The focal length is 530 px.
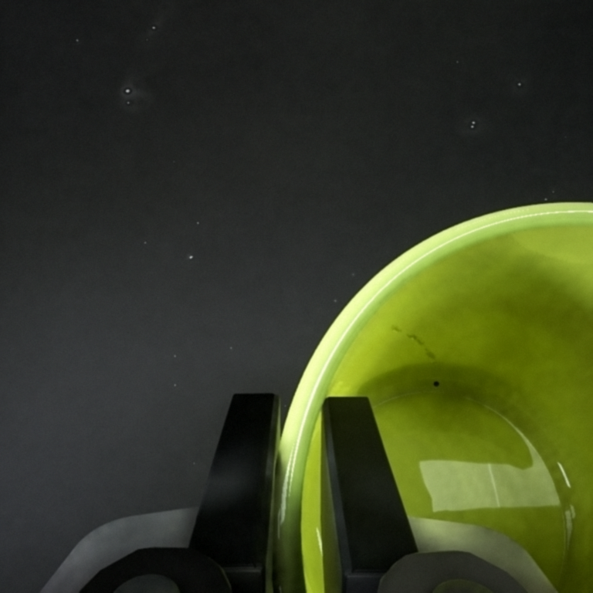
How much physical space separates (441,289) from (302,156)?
11.5 cm

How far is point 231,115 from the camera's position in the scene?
19.6 centimetres

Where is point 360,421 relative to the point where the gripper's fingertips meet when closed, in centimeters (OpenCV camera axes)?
(0.8, -0.8, -1.2)

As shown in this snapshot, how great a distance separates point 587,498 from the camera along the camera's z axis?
13.9 cm

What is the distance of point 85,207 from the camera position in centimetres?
18.2

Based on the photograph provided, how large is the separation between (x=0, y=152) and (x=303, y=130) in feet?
0.357

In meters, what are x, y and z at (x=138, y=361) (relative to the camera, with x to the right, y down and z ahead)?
(-0.049, 0.020, 0.163)

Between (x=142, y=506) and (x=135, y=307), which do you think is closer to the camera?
(x=142, y=506)

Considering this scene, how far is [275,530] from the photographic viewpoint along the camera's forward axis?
2.31 inches

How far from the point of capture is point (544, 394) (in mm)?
138

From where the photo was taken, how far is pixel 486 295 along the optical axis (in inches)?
3.89

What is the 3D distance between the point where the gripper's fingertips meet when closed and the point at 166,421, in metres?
0.086

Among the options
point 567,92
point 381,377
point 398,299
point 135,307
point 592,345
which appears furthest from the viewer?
point 567,92

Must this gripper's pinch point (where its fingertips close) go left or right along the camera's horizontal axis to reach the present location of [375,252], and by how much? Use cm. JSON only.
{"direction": "right", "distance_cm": 2.6}

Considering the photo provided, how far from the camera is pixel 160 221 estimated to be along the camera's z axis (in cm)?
18.0

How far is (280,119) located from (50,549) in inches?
6.16

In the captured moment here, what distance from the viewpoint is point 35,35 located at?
8.17 inches

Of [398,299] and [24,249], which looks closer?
[398,299]

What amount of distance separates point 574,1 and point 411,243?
0.134 metres

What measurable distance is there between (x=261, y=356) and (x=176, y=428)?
3.3 centimetres

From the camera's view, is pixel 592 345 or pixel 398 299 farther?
pixel 592 345

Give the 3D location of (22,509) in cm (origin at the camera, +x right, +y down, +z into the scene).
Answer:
(-7.7, 6.0, 14.8)

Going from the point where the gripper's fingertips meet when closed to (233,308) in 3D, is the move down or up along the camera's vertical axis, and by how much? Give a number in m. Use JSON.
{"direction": "up", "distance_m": 0.020}

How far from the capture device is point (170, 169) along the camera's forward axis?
187 millimetres

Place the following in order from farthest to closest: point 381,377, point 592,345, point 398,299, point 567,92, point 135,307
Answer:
point 567,92 → point 135,307 → point 381,377 → point 592,345 → point 398,299

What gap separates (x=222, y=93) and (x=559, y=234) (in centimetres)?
15.5

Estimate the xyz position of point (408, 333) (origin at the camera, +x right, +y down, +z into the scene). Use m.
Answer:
(0.023, 0.008, 0.110)
